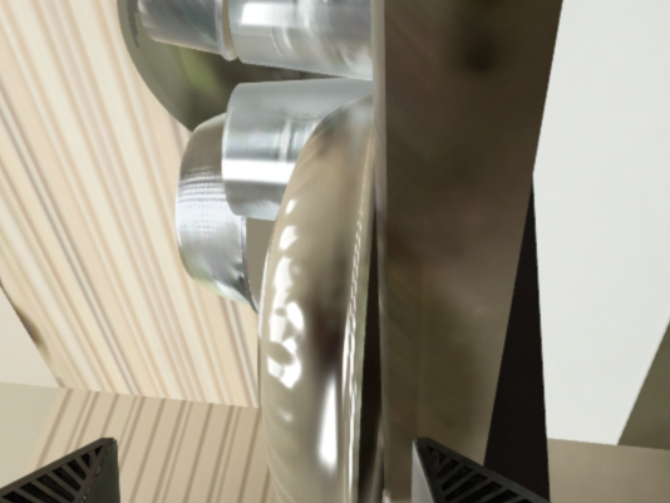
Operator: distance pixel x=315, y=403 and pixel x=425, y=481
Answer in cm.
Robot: 6.0 centimeters.
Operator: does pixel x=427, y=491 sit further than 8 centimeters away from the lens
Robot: Yes.
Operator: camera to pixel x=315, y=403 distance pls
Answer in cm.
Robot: 19.8 centimeters.
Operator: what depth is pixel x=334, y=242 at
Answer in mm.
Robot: 200 millimeters.
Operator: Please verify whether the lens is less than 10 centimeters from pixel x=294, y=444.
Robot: No.
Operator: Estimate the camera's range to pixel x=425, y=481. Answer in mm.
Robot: 141 millimeters.
